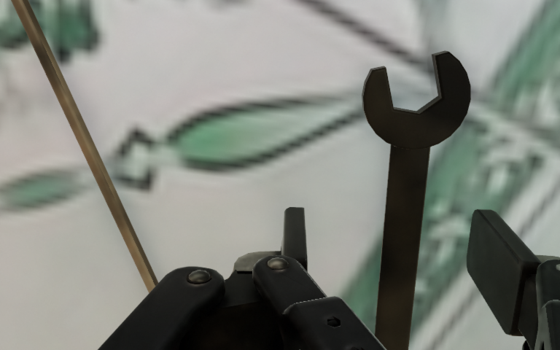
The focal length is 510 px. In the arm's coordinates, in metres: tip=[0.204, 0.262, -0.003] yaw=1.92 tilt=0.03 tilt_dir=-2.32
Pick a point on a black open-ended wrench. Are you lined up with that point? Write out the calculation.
Black open-ended wrench: pixel (432, 121)
Spot straight below the gripper: (379, 214)
Gap right in the image ≈ 0.014 m
Gap up in the image ≈ 0.035 m
Image right, in the arm's axes = (cos(yaw), sin(yaw)) = (cos(1.92), sin(1.92)) = (-0.342, 0.940)
Image up, in the arm's axes = (-sin(yaw), cos(yaw)) = (-0.940, -0.342)
Move = gap right * image right + gap up * image up = 0.014 * (-0.342, 0.940) + 0.035 * (-0.940, -0.342) = (-0.038, 0.001) m
Target = tip + move = (0.204, 0.262) + (-0.038, 0.001) = (0.166, 0.263) m
Distance to move = sqrt((-0.038)^2 + 0.001^2) = 0.038 m
Lined up (within 0.02 m)? 0.038 >= 0.02, so no
